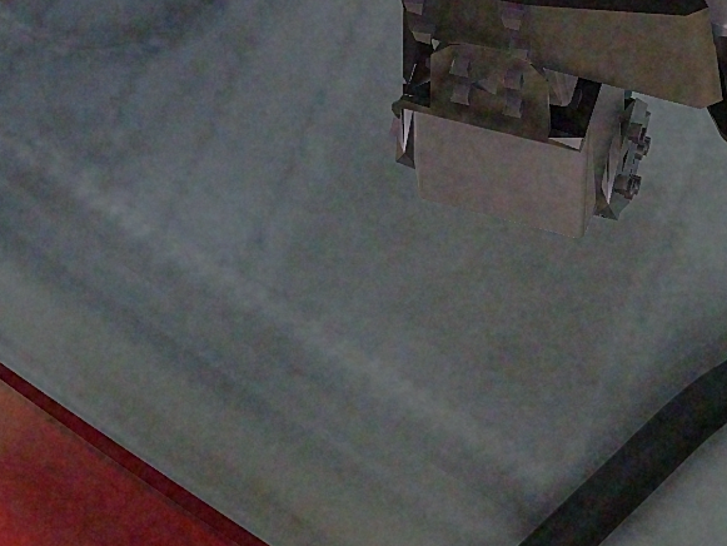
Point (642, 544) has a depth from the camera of 64.7 centimeters.
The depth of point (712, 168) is 69.5 centimeters.
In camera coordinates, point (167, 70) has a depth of 72.0 centimeters.
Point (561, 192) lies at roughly 54.5 centimeters from the camera.
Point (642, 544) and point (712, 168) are 9.8 centimeters apart.
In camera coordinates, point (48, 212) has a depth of 70.2 centimeters.
